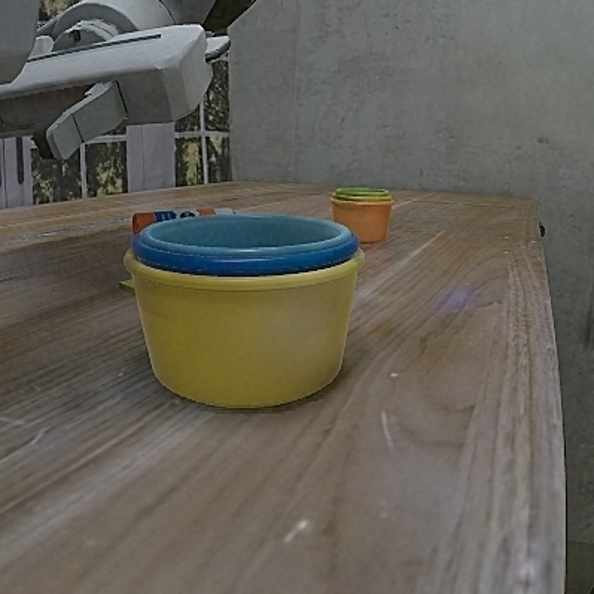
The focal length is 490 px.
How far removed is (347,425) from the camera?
0.503ft

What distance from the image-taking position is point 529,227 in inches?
21.97

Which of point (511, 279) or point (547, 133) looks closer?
point (511, 279)

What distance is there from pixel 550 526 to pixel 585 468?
1.156m

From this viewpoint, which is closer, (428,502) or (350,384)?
(428,502)

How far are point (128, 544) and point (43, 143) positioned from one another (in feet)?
0.609

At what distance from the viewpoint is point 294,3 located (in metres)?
1.057

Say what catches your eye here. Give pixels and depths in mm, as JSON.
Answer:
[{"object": "dark blue container", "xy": [331, 258], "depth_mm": 150}, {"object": "light blue container", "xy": [171, 232], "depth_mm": 192}, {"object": "yellow container", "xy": [283, 338], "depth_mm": 150}]

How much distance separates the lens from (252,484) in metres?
0.124

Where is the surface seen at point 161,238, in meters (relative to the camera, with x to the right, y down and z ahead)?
(-0.053, -0.022, 0.185)

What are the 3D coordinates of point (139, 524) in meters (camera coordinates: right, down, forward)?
(-0.038, 0.056, 0.106)

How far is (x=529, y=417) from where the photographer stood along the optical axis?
0.491 feet

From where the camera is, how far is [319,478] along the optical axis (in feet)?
0.416

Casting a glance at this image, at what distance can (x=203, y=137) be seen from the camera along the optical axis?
3.714ft

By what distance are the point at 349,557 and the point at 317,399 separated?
75mm

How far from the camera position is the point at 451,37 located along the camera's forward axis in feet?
2.992

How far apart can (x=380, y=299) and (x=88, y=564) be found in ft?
0.720

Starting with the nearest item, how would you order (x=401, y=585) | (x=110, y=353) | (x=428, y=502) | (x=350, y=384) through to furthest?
(x=401, y=585) < (x=428, y=502) < (x=350, y=384) < (x=110, y=353)
